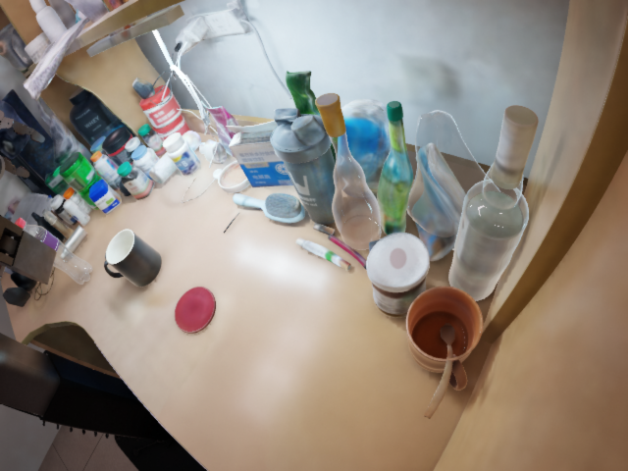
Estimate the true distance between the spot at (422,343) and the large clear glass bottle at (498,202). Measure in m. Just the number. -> 0.244
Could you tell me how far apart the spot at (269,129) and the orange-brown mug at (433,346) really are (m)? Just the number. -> 0.486
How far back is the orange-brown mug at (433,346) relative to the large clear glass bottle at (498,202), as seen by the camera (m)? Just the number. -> 0.138
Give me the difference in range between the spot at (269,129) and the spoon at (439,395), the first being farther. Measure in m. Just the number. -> 0.314
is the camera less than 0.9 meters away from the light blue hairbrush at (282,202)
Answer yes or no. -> yes
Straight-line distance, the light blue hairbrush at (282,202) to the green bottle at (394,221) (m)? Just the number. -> 0.224
